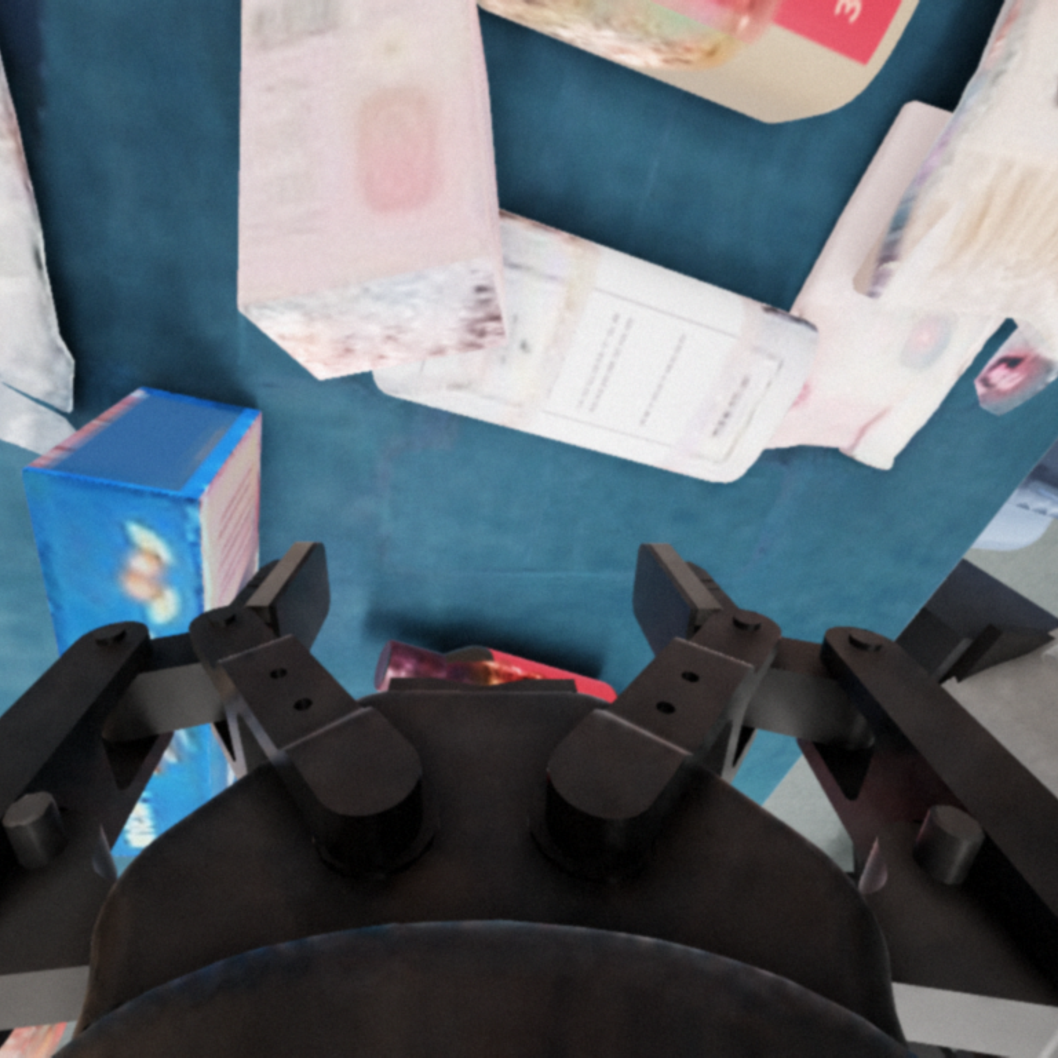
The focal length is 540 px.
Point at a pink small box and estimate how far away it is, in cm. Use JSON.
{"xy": [360, 219], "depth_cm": 13.9}
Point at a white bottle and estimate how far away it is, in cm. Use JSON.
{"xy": [598, 350], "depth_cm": 21.6}
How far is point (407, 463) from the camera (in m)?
0.27
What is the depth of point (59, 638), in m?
0.20
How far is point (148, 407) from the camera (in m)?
0.22
